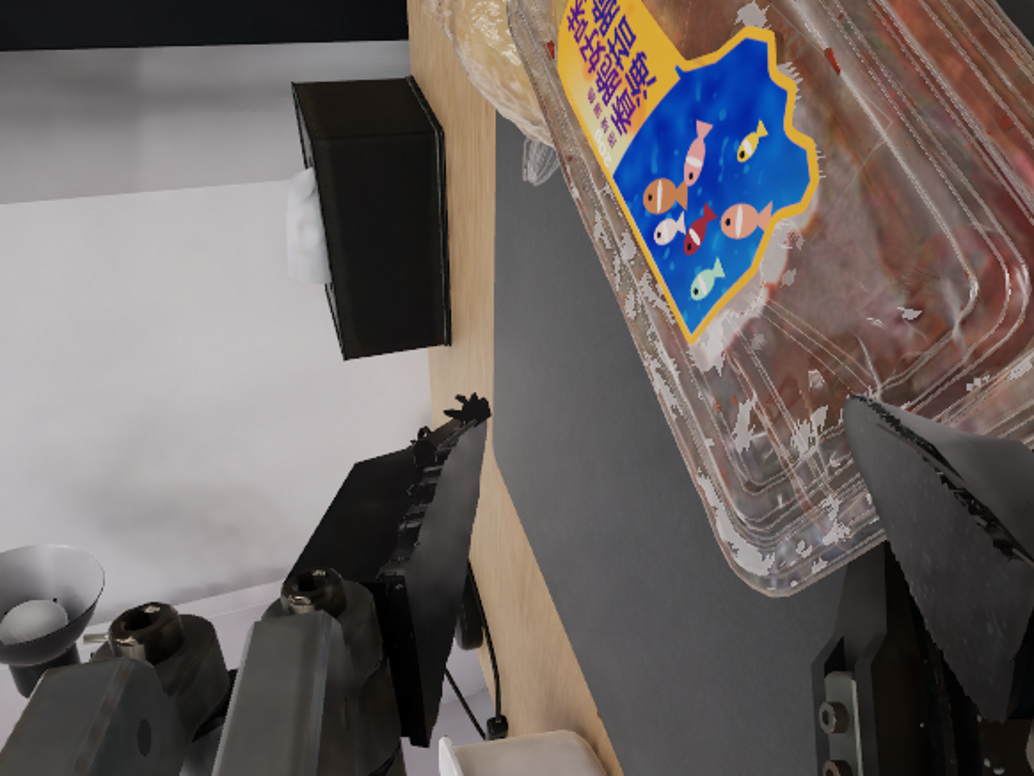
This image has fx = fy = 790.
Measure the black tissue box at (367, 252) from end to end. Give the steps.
True span: about 22.3 cm
Opposite edges: (361, 80), (371, 356)
Apparent span = sqrt((371 - 361)^2 + (356 - 80)^2) = 276 px
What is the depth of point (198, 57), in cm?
85.3
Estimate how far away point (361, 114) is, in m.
0.593
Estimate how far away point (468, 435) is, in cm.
10.7
